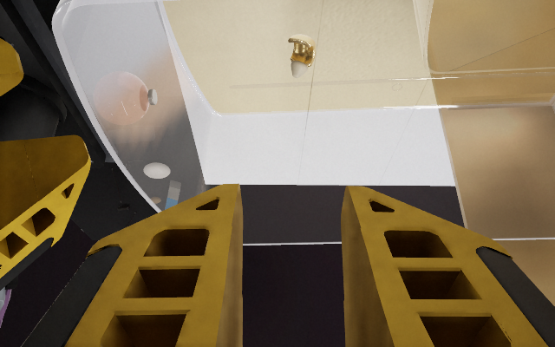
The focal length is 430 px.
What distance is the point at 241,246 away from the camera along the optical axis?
0.106m

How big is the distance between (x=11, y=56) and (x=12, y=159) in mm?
52

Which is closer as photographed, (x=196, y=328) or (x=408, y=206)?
(x=196, y=328)

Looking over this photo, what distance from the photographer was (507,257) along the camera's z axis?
7.5 cm

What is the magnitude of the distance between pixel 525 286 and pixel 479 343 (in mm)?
12

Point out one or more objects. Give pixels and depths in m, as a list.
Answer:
- gold earring (299, 62): 0.160 m

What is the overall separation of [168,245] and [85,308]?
2.5cm

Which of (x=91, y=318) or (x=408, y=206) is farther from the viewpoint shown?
(x=408, y=206)

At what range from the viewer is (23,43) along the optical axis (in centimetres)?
27.0

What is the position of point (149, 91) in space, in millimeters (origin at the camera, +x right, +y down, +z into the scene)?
(-41, -27, 138)

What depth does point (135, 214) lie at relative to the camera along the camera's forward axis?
3.700ft

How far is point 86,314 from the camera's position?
62 millimetres

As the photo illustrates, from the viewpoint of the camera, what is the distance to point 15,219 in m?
0.143

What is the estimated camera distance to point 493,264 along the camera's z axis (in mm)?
73

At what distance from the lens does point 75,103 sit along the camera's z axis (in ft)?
1.107

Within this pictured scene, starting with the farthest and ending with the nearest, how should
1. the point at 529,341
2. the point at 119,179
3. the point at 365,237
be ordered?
the point at 119,179, the point at 365,237, the point at 529,341

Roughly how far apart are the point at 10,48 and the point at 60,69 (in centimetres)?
20.5

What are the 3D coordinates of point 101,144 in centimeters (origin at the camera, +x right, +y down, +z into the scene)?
(-16.0, -2.6, 38.8)
